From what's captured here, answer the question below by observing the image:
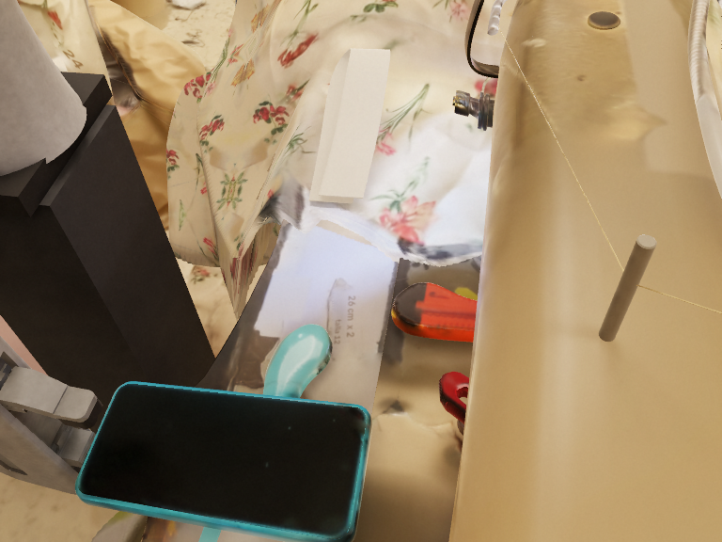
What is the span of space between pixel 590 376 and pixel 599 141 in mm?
99

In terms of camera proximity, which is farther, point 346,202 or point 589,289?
point 346,202

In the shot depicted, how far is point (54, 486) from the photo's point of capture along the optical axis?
0.47 metres

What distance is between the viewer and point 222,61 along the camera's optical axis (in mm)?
859

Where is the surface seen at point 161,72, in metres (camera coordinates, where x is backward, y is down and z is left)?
(-1.449, -0.431, 0.435)

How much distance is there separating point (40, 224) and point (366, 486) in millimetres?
383

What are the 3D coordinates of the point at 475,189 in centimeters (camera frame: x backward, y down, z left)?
(-54.4, -6.6, -9.3)

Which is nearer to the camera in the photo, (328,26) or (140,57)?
(328,26)

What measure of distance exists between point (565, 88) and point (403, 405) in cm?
23.5

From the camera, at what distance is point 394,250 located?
0.51 meters

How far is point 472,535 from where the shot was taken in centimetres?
17.0

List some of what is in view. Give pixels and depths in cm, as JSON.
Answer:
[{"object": "orange box cutter", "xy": [421, 316], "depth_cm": 45.5}, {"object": "phone", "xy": [224, 439], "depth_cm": 39.5}]

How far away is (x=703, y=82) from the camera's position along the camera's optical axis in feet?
0.80

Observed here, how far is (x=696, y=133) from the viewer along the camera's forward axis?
24.1 cm

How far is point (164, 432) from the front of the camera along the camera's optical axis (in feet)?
1.32

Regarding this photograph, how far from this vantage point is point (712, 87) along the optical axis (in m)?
0.24

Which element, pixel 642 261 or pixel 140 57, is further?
pixel 140 57

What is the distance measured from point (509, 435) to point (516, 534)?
0.090 ft
